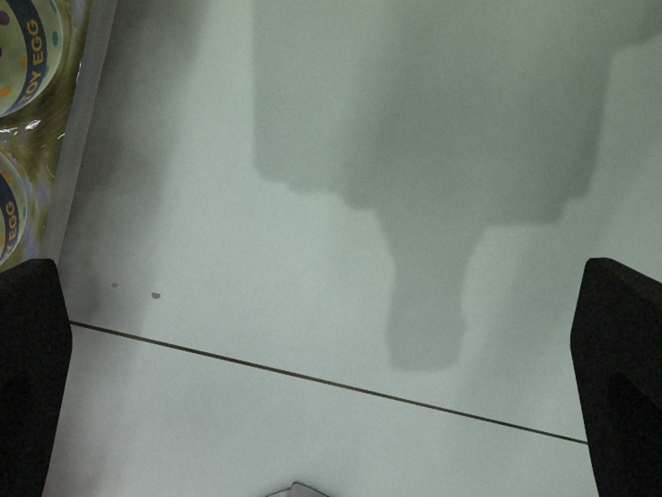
3D distance between point x=331, y=275 and point x=534, y=398 (m): 0.110
3D distance between point x=472, y=208 and point x=581, y=344 (m): 0.213
3D distance between point x=512, y=328 and point x=451, y=31 (m): 0.127
point x=512, y=328 depth (from camera) (m): 0.340
point x=534, y=398 depth estimate (m): 0.357
nearer the camera, point x=581, y=344 or point x=331, y=275: point x=581, y=344
range to point x=472, y=208 (m): 0.314
camera depth of point x=451, y=31 (m): 0.283
